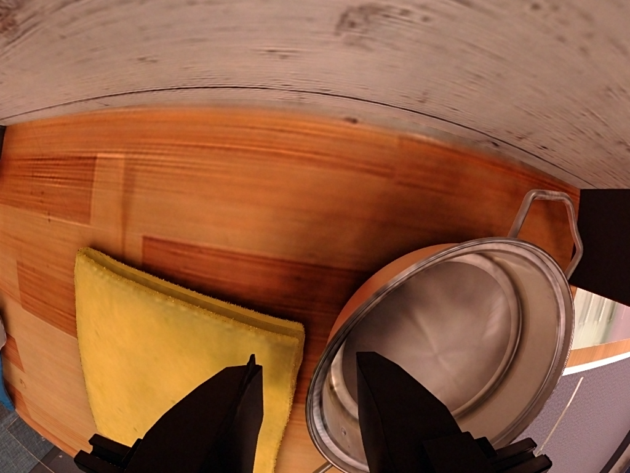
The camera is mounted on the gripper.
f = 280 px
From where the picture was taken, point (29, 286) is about 3.8 in away.
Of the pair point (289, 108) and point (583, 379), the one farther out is point (583, 379).
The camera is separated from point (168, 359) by 3.5 in.
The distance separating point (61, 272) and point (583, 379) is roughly 67.8 in.
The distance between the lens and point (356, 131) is 3.5 in.
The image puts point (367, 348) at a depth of 3.8 in.
